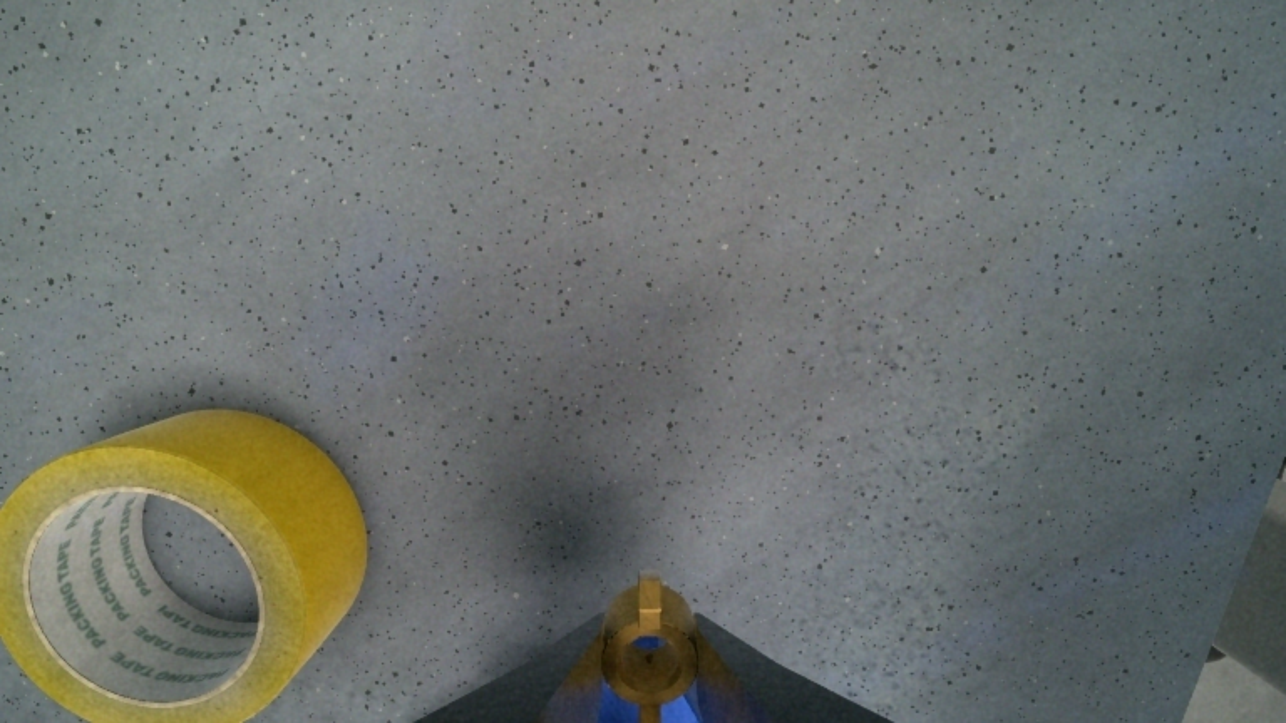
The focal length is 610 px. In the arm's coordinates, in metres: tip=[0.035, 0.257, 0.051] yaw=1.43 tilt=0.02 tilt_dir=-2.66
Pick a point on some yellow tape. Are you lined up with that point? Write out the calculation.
Yellow tape: at (84, 529)
Spot straight below the gripper: (650, 484)
Gap right in the image ~ -0.201 m
Gap up in the image ~ -0.005 m
Image right, in the arm's axes = (cos(yaw), sin(yaw)) = (cos(1.43), sin(1.43)) = (0.140, 0.990)
Image up, in the arm's axes = (-sin(yaw), cos(yaw)) = (-0.990, 0.140)
Move = gap right * image right + gap up * image up = -0.201 * (0.140, 0.990) + (-0.005) * (-0.990, 0.140) = (-0.023, -0.200) m
Target = tip + move = (0.035, 0.257) + (-0.023, -0.200) = (0.012, 0.057) m
Length of the move = sqrt((-0.023)**2 + (-0.200)**2) = 0.201 m
Lined up (within 0.02 m)? 0.201 >= 0.02, so no
